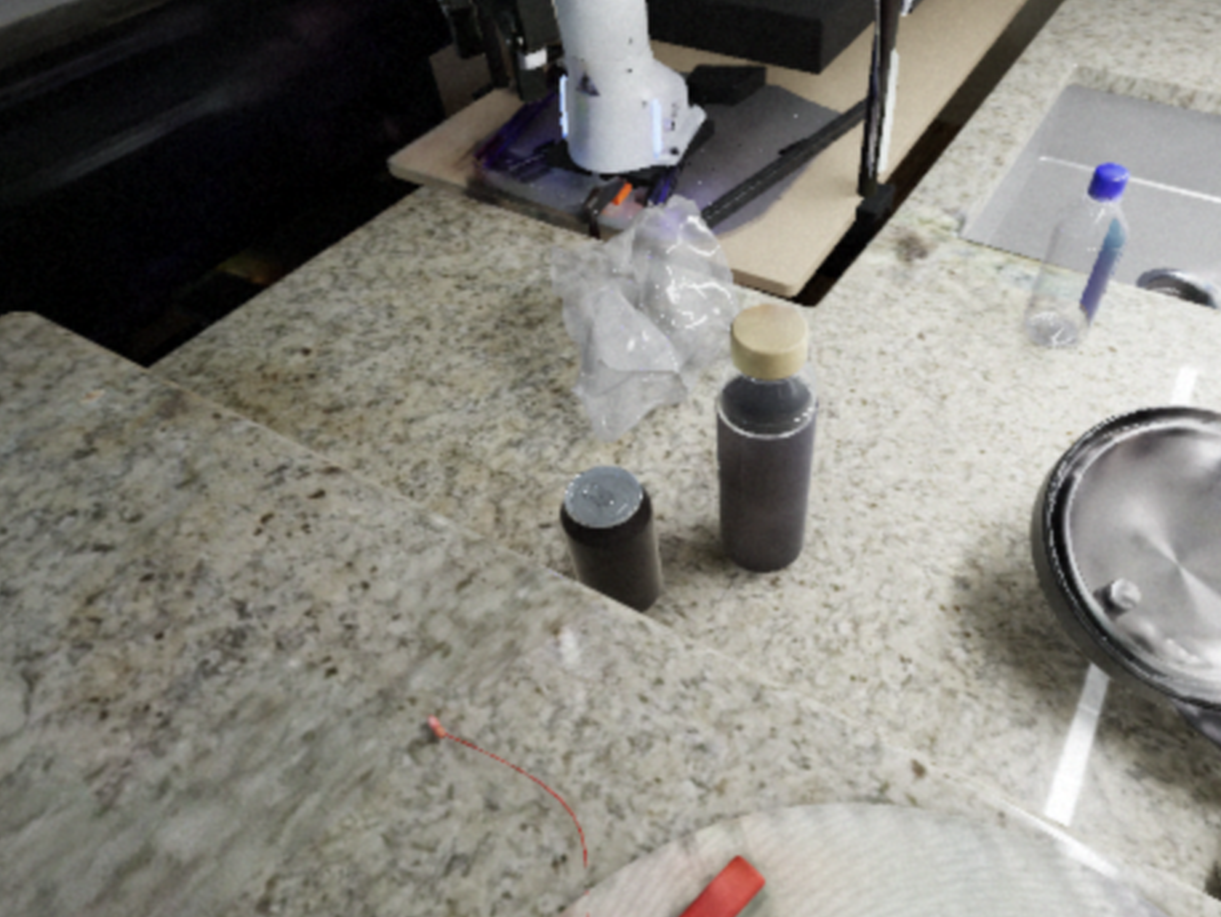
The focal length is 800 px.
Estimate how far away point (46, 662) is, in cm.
48.5
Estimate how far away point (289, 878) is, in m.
0.406
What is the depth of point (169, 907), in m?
0.398
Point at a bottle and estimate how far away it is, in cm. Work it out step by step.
Pixel: (779, 441)
Endpoints: (717, 466), (813, 466)
Apparent span = 813 - 717 = 96 px
Actual span ≈ 6.9 cm
Distance from the camera = focal length × actual span / apparent span = 800 × 6.9 / 96 = 57.5 cm
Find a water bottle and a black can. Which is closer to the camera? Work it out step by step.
Water bottle: pixel (1086, 270), depth ≈ 76.1 cm
Black can: pixel (627, 531), depth ≈ 55.0 cm
Compare the depths: 55.0 < 76.1
Closer to the camera: black can
